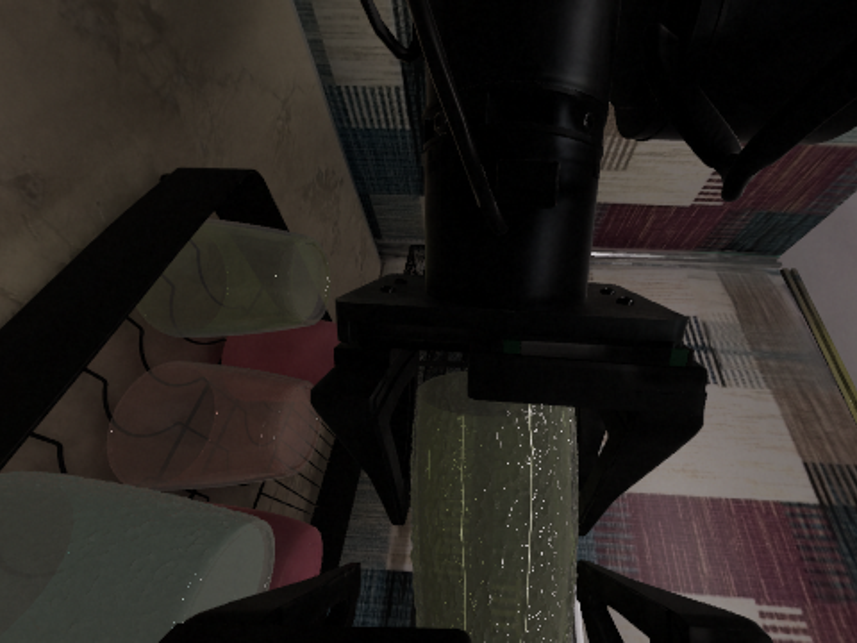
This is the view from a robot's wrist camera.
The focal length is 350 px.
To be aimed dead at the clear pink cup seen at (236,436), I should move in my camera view up.
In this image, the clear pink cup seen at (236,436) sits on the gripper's left.
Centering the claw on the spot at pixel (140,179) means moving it 22.2 cm to the left and 21.3 cm up.
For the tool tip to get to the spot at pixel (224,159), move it 21.6 cm to the left, 26.7 cm up and 14.2 cm forward.
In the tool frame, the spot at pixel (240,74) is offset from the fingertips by 21.2 cm to the left, 35.6 cm up and 15.0 cm forward.
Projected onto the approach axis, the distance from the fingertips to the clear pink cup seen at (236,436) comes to 5.0 cm.
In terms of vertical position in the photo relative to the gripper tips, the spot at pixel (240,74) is further up.
